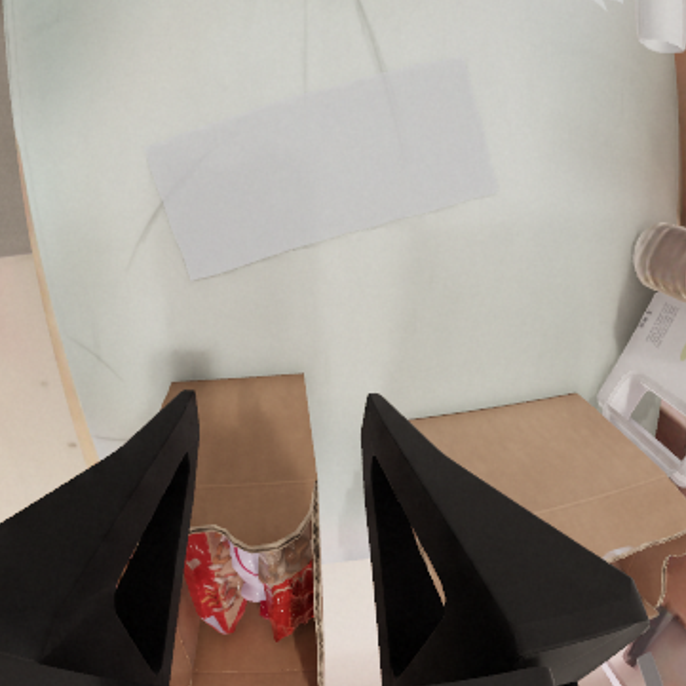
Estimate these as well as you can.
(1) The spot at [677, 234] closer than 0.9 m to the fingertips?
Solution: Yes.
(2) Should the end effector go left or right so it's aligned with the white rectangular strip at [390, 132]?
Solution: Right.
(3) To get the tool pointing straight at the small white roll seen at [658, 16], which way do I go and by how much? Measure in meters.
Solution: Right 0.306 m, then up 0.147 m.
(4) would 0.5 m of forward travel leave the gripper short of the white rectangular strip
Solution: No.
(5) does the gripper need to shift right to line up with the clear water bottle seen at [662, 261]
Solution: Yes.
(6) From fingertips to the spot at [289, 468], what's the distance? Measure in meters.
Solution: ~0.167 m.
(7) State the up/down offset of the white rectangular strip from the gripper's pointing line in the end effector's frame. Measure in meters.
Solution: Up 0.016 m.
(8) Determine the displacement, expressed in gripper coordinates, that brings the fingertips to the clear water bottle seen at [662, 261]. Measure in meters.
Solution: Right 0.314 m, then down 0.051 m, then forward 0.213 m.
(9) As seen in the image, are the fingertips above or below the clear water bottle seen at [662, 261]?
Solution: Below.
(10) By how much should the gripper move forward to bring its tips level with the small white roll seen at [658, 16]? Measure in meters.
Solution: ~0.271 m.
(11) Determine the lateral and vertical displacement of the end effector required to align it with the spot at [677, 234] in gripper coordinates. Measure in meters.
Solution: Right 0.327 m, then down 0.027 m.
